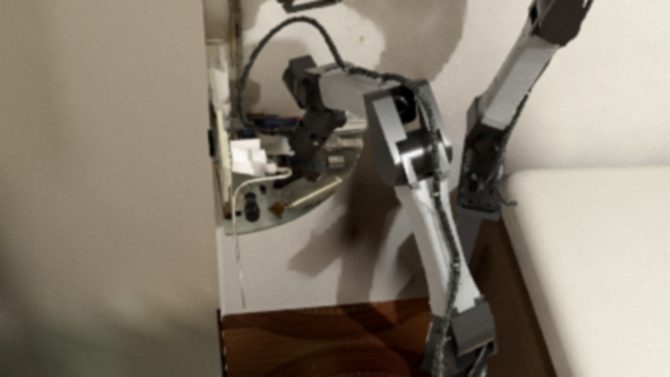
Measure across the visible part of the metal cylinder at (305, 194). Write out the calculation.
Actual size ≈ 13.4 cm
Opposite edges: (271, 214), (335, 179)
Apparent size = √((335 − 271)² + (214 − 179)²) = 73 px
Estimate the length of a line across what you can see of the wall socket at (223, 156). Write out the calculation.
Actual size ≈ 13.3 cm
Opposite edges: (219, 110), (228, 201)
Apparent size = √((228 − 219)² + (201 − 110)²) = 91 px
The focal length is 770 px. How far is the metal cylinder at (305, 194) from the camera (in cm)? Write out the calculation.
Depth = focal length × actual size / apparent size = 770 × 13.4 / 73 = 141.3 cm
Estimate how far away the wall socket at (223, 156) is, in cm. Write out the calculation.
Depth = focal length × actual size / apparent size = 770 × 13.3 / 91 = 112.5 cm
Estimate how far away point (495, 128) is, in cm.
134.9
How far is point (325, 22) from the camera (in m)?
1.346
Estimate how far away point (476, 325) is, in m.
1.094
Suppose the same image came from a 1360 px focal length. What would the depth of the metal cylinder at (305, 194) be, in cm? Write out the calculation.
Depth = focal length × actual size / apparent size = 1360 × 13.4 / 73 = 249.6 cm
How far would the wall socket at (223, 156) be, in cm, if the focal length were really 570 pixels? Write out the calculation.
Depth = focal length × actual size / apparent size = 570 × 13.3 / 91 = 83.3 cm
